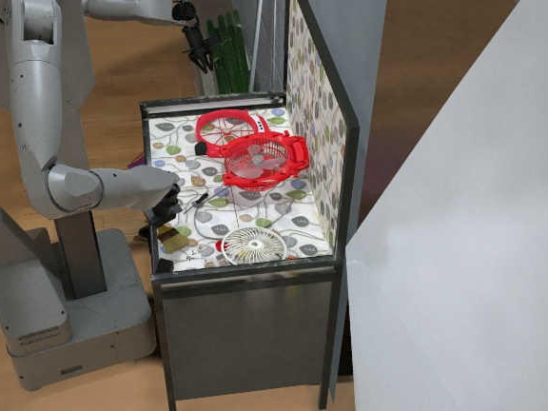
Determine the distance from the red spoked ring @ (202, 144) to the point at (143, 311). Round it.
A straight line from the red spoked ring @ (202, 144) to the point at (143, 311) would be 2 feet long.

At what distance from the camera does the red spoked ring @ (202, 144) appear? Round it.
The depth of the red spoked ring @ (202, 144) is 8 feet.

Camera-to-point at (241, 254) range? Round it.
Relative to the camera, the point at (241, 254) sits at a depth of 7 feet.

